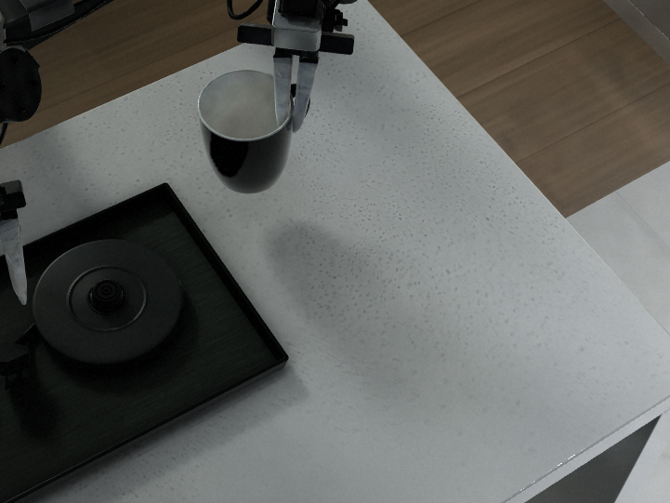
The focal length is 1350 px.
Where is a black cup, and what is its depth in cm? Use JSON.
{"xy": [234, 139], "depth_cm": 124.8}
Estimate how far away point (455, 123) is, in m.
1.470
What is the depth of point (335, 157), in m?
1.430
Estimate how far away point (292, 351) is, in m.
1.293
